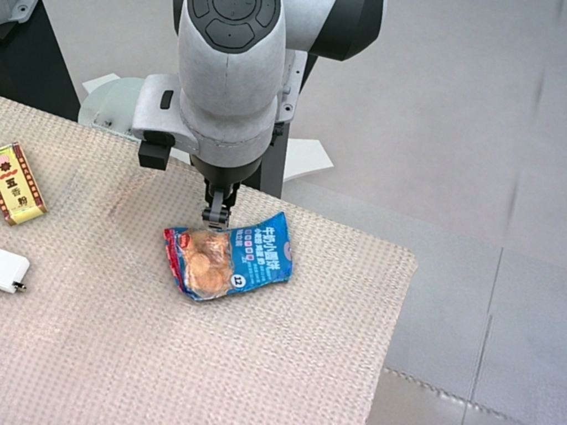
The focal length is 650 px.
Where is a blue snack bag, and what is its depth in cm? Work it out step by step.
Pixel: (214, 257)
Edge pixels: (170, 266), (290, 248)
Apparent size = sqrt((290 - 170)**2 + (266 - 248)**2) = 121 px
Real size ~ 17.4 cm
Distance from the camera = focal length * real size / apparent size = 650 * 17.4 / 121 = 93.5 cm
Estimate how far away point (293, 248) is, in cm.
97.3
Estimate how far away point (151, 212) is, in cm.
98.5
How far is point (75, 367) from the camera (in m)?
0.875
